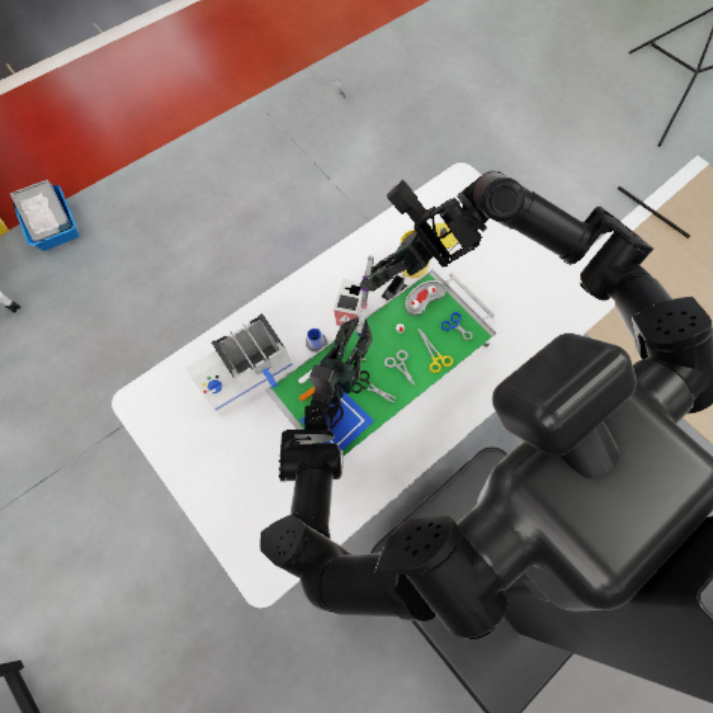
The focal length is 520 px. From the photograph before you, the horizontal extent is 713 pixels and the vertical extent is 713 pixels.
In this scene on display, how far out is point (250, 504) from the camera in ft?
3.943

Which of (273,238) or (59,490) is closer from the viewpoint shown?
(59,490)

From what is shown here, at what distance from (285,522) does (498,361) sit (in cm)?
70.2

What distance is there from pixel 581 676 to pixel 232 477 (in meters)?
1.393

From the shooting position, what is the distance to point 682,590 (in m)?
0.506

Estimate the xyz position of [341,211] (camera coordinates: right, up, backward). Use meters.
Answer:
(-0.066, 0.688, -2.527)

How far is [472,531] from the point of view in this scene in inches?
24.38

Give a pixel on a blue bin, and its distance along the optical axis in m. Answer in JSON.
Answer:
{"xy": [62, 235], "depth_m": 2.490}

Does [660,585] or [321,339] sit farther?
[321,339]

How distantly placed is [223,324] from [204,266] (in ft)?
3.779

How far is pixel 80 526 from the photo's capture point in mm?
2002

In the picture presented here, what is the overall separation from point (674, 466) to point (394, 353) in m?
0.737

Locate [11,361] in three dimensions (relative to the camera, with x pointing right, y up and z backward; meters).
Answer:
(-1.428, -0.023, -2.309)

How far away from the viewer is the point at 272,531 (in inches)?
34.89

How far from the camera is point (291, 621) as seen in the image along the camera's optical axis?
1.808 metres

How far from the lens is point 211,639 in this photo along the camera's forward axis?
5.925 ft

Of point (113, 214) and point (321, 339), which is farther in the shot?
point (113, 214)

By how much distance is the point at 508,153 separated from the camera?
261.7cm
